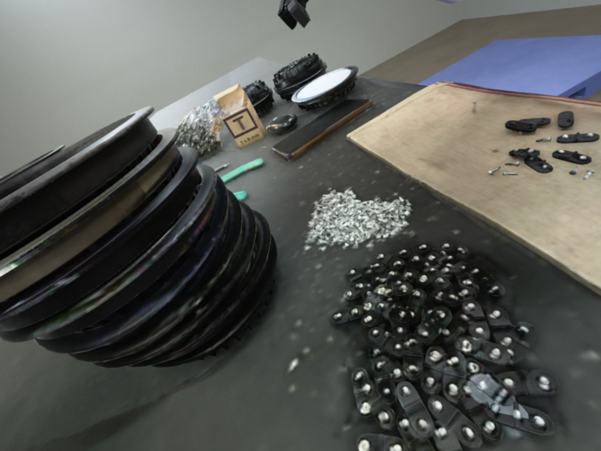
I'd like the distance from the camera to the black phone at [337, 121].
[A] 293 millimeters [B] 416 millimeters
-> [B] 416 millimeters
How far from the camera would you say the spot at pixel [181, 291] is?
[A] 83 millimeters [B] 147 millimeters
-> [B] 147 millimeters
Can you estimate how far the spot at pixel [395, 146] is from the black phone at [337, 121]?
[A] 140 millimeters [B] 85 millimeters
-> [A] 140 millimeters
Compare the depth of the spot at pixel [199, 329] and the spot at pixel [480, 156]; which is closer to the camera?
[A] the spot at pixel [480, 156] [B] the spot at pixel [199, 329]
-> [B] the spot at pixel [199, 329]
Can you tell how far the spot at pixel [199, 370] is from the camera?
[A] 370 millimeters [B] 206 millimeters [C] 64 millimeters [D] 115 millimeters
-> [B] 206 millimeters
